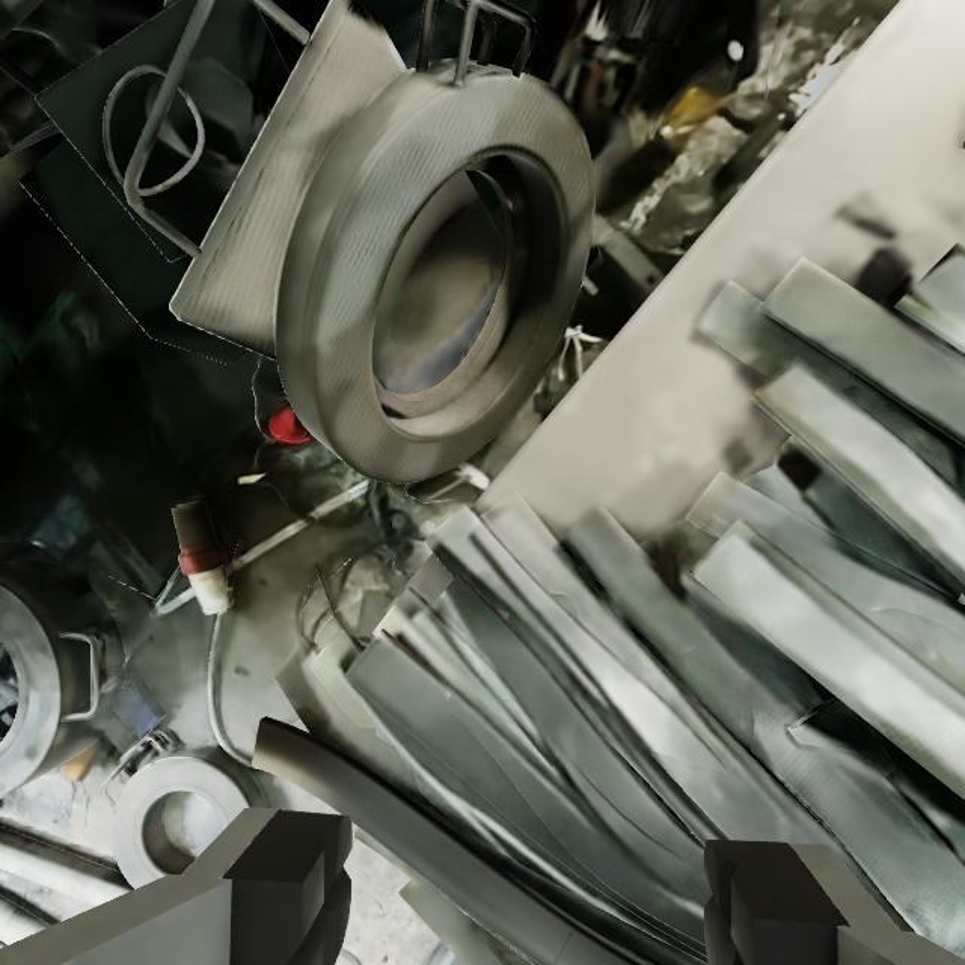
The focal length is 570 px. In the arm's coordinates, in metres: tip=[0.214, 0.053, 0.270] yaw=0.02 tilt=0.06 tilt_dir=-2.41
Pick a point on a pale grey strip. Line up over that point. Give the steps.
Pale grey strip: at (852, 662)
Going straight down, the gripper lands at: (551, 588)
Offset right in the image ≈ 0.114 m
Offset up in the image ≈ -0.014 m
Image right, in the arm's axes = (cos(yaw), sin(yaw)) = (cos(0.02), sin(0.02)) = (1.000, 0.020)
Image up, in the arm's axes = (-sin(yaw), cos(yaw)) = (-0.020, 1.000)
Move = offset right × image right + offset up × image up = 0.114 × (1.000, 0.020) + (-0.014) × (-0.020, 1.000) = (0.114, -0.012) m
Target = tip + move = (0.214, 0.053) + (0.114, -0.012) = (0.328, 0.041) m
Length of the move = √(0.114² + (-0.012)²) = 0.115 m
Lined up to begin with (within 0.02 m)? 0.115 ≥ 0.02, so no
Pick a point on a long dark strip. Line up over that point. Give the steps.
Long dark strip: at (335, 771)
Going straight down, the gripper lands at: (551, 588)
Offset right in the image ≈ -0.104 m
Offset up in the image ≈ -0.090 m
Image right, in the arm's axes = (cos(yaw), sin(yaw)) = (cos(0.02), sin(0.02)) = (1.000, 0.020)
Image up, in the arm's axes = (-sin(yaw), cos(yaw)) = (-0.020, 1.000)
Move = offset right × image right + offset up × image up = -0.104 × (1.000, 0.020) + (-0.090) × (-0.020, 1.000) = (-0.102, -0.092) m
Target = tip + move = (0.214, 0.053) + (-0.102, -0.092) = (0.112, -0.039) m
Length of the move = √((-0.102)² + (-0.092)²) = 0.137 m
Lined up to begin with (within 0.02 m)? 0.137 ≥ 0.02, so no
